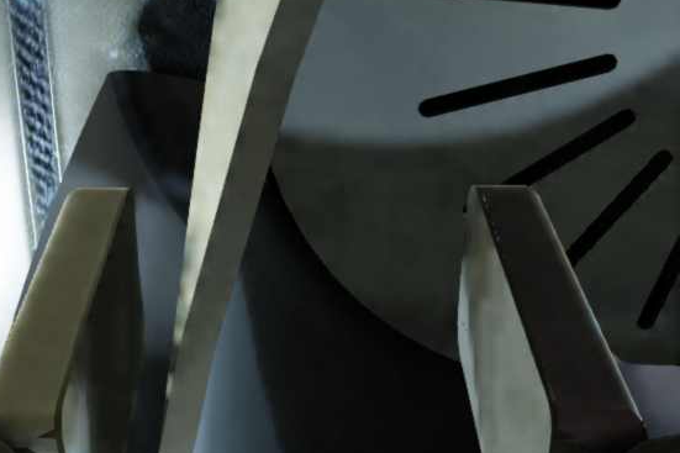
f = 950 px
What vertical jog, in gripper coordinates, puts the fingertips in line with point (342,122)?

down by 1.9 cm

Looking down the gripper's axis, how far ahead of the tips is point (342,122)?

roughly 8.6 cm

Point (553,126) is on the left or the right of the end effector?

right

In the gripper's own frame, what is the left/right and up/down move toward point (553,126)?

right by 5.3 cm; down by 2.1 cm

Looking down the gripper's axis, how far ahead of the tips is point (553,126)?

roughly 8.8 cm

